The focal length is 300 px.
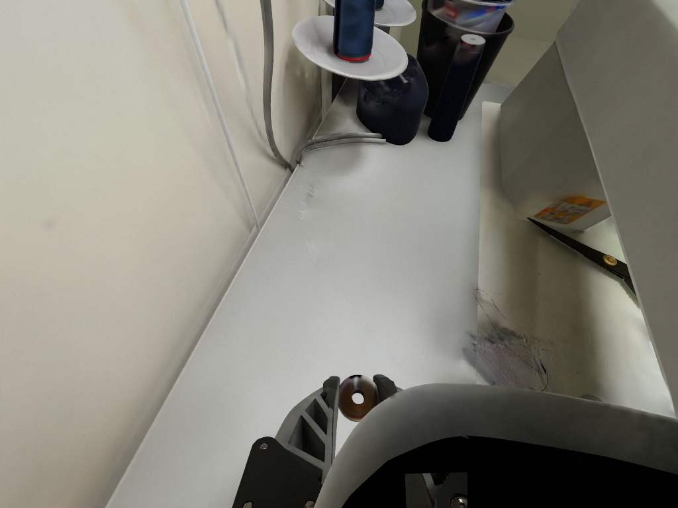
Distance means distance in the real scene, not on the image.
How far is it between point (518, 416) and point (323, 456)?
0.341ft

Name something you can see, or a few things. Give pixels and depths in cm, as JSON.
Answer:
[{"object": "dark blue cylinder", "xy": [359, 24], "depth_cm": 30.8}, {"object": "slim dark navy cylinder", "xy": [446, 125], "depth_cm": 44.7}, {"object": "grey cable", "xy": [300, 149], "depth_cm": 43.9}, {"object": "black scissors", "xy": [622, 266], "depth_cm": 33.7}]

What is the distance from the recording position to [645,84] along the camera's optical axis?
0.21 m

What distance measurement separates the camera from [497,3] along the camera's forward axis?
0.37m

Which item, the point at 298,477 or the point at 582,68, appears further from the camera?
the point at 582,68

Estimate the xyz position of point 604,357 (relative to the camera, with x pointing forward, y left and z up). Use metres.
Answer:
(0.290, -0.256, -0.100)

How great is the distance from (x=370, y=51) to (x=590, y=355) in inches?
15.36

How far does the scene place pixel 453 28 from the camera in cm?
39.0

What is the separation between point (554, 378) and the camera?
278 millimetres

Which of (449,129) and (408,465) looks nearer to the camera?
(408,465)

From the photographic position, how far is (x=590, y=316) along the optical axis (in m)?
0.31

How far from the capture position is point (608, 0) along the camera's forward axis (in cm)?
28.1

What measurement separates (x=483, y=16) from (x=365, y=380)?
0.46 m

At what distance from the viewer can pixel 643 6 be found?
0.756 feet

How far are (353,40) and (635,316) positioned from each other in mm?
415

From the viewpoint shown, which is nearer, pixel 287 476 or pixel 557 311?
pixel 287 476

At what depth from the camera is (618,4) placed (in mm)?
264

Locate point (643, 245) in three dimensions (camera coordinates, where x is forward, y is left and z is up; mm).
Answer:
(175, -177, 5)
